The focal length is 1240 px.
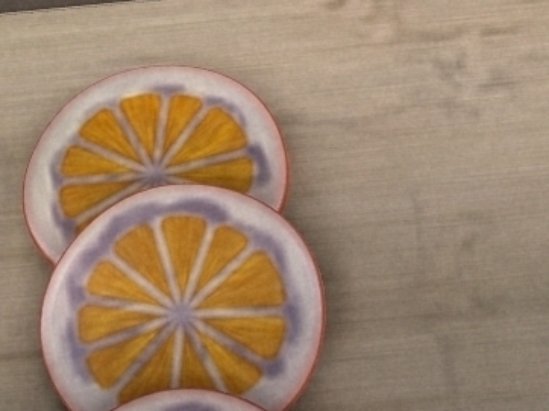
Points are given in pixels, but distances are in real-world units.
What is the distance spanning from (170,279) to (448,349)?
0.06 meters

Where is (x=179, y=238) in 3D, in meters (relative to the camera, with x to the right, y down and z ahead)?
(-0.019, 0.007, 0.249)

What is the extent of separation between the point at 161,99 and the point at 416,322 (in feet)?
0.24

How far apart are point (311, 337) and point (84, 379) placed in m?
0.04

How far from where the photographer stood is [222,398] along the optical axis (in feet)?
0.77

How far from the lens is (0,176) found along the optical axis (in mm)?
270

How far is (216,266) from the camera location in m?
0.25

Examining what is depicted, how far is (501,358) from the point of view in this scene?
0.791 feet

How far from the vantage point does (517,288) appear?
0.25 metres

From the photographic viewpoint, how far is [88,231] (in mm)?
251

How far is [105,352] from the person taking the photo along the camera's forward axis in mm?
243

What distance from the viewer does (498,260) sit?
9.83 inches

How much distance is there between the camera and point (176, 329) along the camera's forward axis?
244mm

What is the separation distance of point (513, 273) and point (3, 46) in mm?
126

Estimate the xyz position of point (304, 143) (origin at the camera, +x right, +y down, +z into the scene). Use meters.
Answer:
(0.006, -0.013, 0.266)

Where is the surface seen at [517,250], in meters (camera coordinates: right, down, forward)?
(0.050, 0.009, 0.250)
